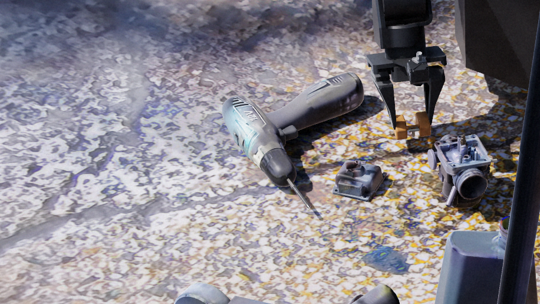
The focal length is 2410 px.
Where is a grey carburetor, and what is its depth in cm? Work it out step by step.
Pixel: (473, 164)
Edges: (451, 134), (479, 201)
Size in the image = sqrt((479 - 451)^2 + (201 - 134)^2) = 73 px
Physical size: about 10.3 cm
Depth = focal length * physical size / size in the image = 2410 * 10.3 / 73 = 340.0 cm
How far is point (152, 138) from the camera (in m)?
3.406
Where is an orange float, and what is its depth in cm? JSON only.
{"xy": [421, 123], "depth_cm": 333.1}
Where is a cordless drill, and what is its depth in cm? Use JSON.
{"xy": [274, 130], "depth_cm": 333.0}
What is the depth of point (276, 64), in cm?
354.6
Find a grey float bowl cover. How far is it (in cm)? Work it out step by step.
Pixel: (360, 182)
Edges: (336, 174), (380, 184)
Size in the image = sqrt((380 - 336)^2 + (184 - 174)^2) = 45 px
Physical size: about 6.3 cm
Depth = focal length * physical size / size in the image = 2410 * 6.3 / 45 = 337.4 cm
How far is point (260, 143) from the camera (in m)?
3.305
